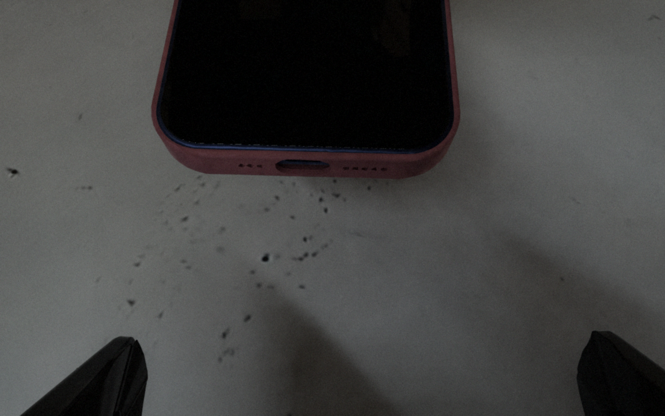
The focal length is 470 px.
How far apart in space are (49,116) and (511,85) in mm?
205

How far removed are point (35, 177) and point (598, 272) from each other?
8.94 inches

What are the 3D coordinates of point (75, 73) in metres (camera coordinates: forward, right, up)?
(0.217, -0.118, 0.062)

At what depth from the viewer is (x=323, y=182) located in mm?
194

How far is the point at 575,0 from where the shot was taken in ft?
0.76

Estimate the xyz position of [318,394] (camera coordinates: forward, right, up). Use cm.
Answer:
(16.2, -0.5, -6.4)

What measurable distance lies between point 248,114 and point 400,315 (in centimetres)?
9.7

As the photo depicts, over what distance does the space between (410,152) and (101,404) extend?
0.08 metres

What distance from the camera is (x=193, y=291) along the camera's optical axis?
0.18 m

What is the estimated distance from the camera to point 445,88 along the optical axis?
0.12m

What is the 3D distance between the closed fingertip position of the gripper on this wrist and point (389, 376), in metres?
0.07

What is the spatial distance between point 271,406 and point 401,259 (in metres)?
0.07

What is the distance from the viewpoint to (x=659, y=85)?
8.29 inches

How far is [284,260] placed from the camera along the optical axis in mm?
181

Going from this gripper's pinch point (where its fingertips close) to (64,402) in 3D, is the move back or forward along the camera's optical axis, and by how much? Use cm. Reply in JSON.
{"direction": "back", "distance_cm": 2.4}

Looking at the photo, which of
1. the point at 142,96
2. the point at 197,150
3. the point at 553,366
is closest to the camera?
the point at 197,150

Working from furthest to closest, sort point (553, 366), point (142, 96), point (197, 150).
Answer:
point (142, 96) > point (553, 366) > point (197, 150)

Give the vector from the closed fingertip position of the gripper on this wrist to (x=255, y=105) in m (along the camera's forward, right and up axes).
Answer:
(0.011, -0.024, 0.056)

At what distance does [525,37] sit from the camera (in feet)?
0.73

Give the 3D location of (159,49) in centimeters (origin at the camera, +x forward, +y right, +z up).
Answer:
(22.2, -8.1, 7.5)

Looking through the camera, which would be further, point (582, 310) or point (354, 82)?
point (582, 310)

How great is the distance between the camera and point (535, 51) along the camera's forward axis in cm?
21.9

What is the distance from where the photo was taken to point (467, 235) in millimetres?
184

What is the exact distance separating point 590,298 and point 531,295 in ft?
0.07

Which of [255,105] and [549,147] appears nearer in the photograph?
[255,105]

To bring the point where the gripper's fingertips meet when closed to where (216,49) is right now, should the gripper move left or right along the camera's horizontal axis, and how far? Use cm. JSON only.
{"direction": "left", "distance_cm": 3.5}
